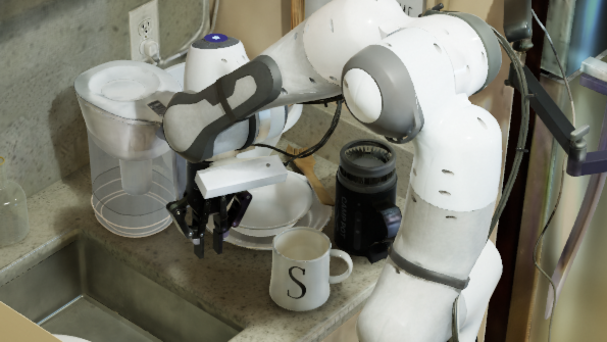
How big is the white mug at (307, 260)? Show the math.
Physical size ≈ 13.5 cm
Endpoints: (272, 299), (328, 238)
Size in pixels = √((328 - 272)² + (299 - 238)²) = 83 px
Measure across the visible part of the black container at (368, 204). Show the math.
Physical size ≈ 19.8 cm
Endpoints: (366, 257), (371, 138)
Size in pixels = √((371 - 366)² + (257 - 138)²) = 119 px
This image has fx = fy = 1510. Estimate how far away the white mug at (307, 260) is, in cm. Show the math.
Distance from the camera = focal length × physical size / size in pixels = 1510 × 13.5 / 83 = 245.6 cm
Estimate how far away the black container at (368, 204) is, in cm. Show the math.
Distance from the camera = focal length × physical size / size in pixels = 1510 × 19.8 / 119 = 251.2 cm
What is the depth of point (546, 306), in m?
2.75
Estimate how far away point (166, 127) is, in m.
2.08
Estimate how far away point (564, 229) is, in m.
2.67
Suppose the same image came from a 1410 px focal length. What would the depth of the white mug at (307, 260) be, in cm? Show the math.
Distance from the camera = focal length × physical size / size in pixels = 1410 × 13.5 / 83 = 229.3 cm
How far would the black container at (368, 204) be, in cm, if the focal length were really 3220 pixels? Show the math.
Distance from the camera = focal length × physical size / size in pixels = 3220 × 19.8 / 119 = 535.8 cm
